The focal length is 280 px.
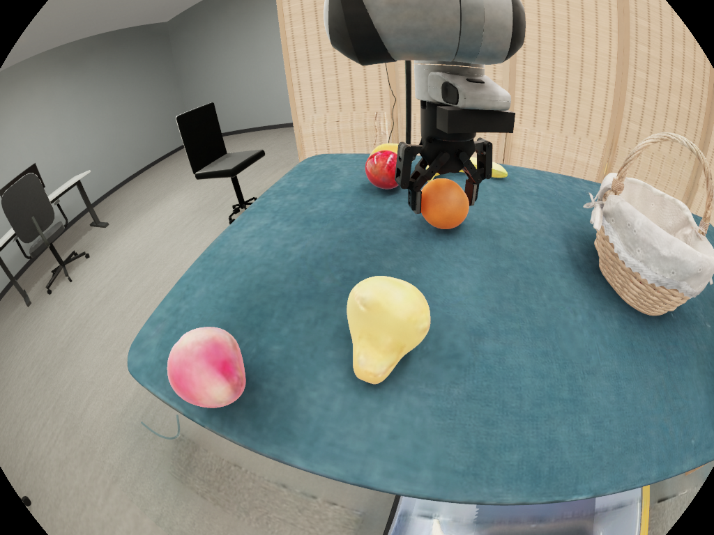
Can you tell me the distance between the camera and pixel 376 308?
0.218 metres

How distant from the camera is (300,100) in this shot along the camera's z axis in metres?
1.160

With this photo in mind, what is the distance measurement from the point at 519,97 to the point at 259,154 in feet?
5.427

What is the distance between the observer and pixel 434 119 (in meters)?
0.297

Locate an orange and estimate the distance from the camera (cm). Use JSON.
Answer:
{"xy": [436, 200], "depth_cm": 37.2}

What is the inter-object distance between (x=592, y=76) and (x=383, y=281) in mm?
1275

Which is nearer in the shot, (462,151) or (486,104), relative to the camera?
(486,104)

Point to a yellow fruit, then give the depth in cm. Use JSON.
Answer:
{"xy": [378, 326], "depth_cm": 22.2}

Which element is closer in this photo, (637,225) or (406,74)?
(637,225)

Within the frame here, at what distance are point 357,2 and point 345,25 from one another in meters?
0.022

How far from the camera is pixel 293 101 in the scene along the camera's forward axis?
1.167 metres

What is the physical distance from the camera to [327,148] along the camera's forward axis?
4.201ft

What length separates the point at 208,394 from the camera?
18.8 centimetres

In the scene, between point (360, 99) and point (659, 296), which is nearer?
point (659, 296)

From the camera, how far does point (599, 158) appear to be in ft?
2.760

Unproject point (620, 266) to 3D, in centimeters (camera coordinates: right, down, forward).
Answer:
(34.8, -0.1, 25.7)

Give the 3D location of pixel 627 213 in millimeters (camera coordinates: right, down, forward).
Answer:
(323, -64, 221)

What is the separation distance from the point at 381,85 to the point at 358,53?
3.375ft

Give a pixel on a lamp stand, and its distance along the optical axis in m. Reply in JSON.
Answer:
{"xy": [408, 76], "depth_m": 0.724}

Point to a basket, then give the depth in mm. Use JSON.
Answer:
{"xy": [660, 223], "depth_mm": 272}

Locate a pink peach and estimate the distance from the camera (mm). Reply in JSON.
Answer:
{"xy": [199, 360], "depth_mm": 195}

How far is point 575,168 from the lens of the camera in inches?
36.63
